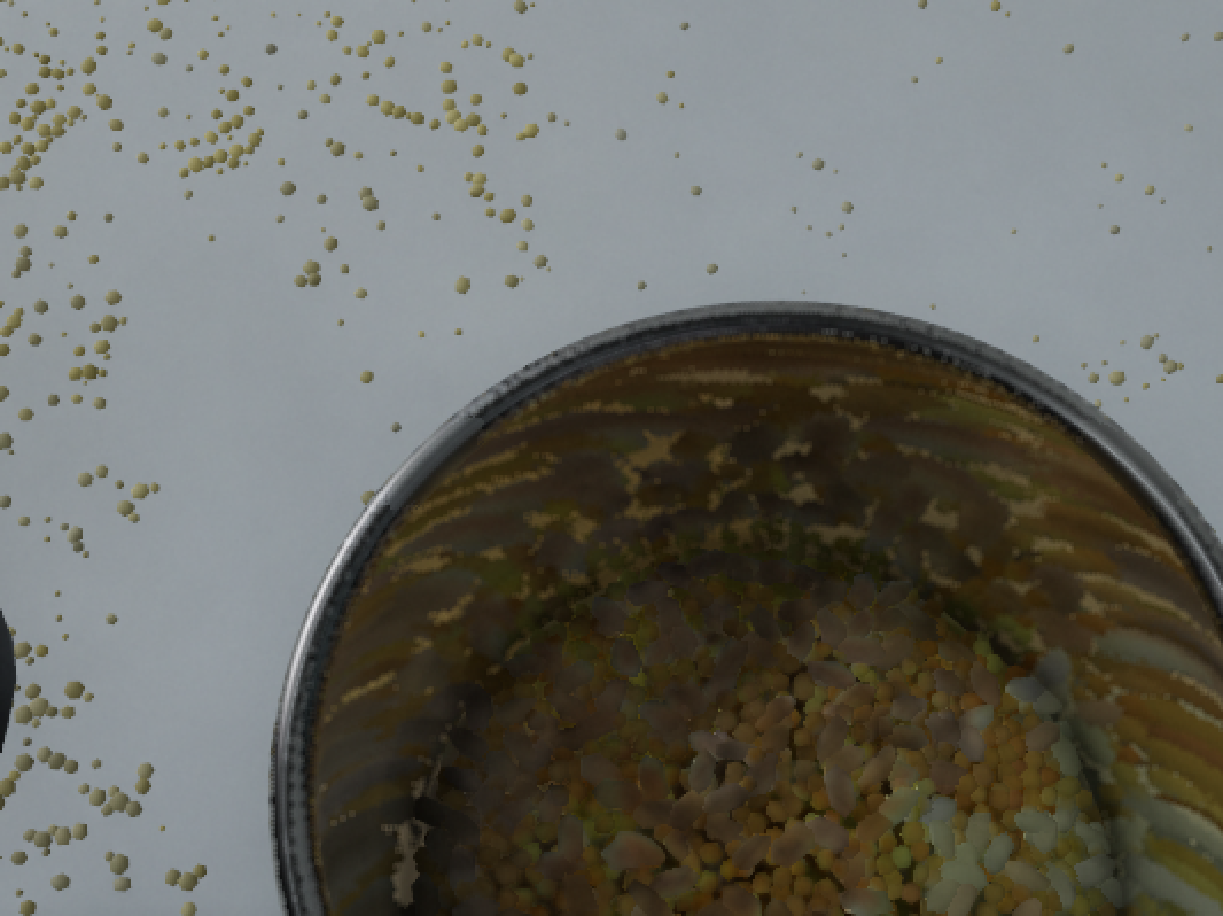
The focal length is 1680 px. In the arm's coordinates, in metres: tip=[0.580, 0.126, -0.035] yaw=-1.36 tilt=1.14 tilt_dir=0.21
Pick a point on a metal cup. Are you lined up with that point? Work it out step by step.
Metal cup: pixel (1065, 549)
Where the gripper would land if lowered vertically: (765, 745)
Offset right in the image ≈ 0.025 m
Offset up in the image ≈ 0.010 m
Image right, in the arm's axes = (cos(yaw), sin(yaw)) = (cos(-1.36), sin(-1.36)) = (0.209, -0.978)
Image up, in the arm's axes = (-sin(yaw), cos(yaw)) = (0.978, 0.209)
Move = offset right × image right + offset up × image up = 0.025 × (0.209, -0.978) + 0.010 × (0.978, 0.209) = (0.015, -0.022) m
Goal = tip + move = (0.580, 0.126) + (0.015, -0.022) = (0.595, 0.104) m
Distance to move = √(0.015² + (-0.022)²) = 0.027 m
Lined up (within 0.02 m)? 0.027 ≥ 0.02, so no
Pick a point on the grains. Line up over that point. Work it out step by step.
Grains: pixel (863, 646)
Where the gripper would land if lowered vertically: (765, 745)
Offset right in the image ≈ 0.009 m
Offset up in the image ≈ 0.009 m
Image right, in the arm's axes = (cos(yaw), sin(yaw)) = (cos(-1.36), sin(-1.36)) = (0.209, -0.978)
Image up, in the arm's axes = (-sin(yaw), cos(yaw)) = (0.978, 0.209)
Move = offset right × image right + offset up × image up = 0.009 × (0.209, -0.978) + 0.009 × (0.978, 0.209) = (0.011, -0.007) m
Goal = tip + move = (0.580, 0.126) + (0.011, -0.007) = (0.591, 0.119) m
Distance to move = √(0.011² + (-0.007)²) = 0.013 m
Lined up to begin with (within 0.02 m)? 0.013 < 0.02, so yes
